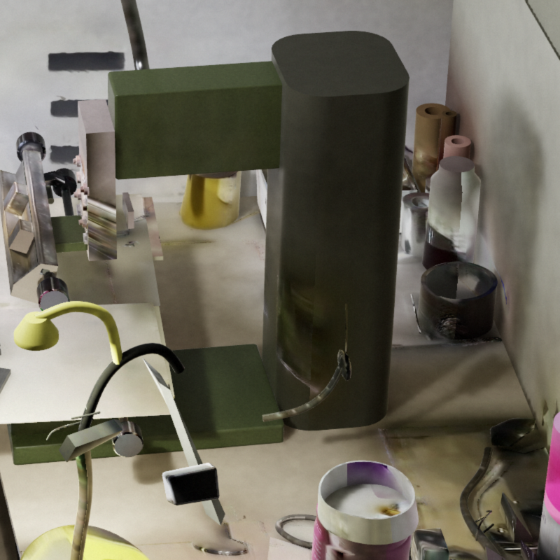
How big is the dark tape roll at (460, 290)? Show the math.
Real size ≈ 9.0 cm
Opposite edges: (419, 297), (495, 304)
Size in the image = √((495 − 419)² + (304 − 297)²) = 76 px
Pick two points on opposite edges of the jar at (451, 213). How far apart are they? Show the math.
Real size ≈ 6.1 cm
Opposite edges: (427, 211), (477, 216)
Size in the image = √((477 − 427)² + (216 − 211)²) = 50 px
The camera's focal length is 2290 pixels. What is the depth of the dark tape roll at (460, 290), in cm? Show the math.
Distance = focal length × real size / size in the image = 2290 × 9.0 / 76 = 271.2 cm
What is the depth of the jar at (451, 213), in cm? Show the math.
Distance = focal length × real size / size in the image = 2290 × 6.1 / 50 = 279.4 cm
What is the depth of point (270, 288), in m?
2.545
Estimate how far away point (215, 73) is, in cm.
241.0
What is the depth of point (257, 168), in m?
2.434
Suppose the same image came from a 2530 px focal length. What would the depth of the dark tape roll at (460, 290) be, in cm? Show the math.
Distance = focal length × real size / size in the image = 2530 × 9.0 / 76 = 299.6 cm
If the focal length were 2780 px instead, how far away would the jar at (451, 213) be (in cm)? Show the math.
Distance = focal length × real size / size in the image = 2780 × 6.1 / 50 = 339.2 cm
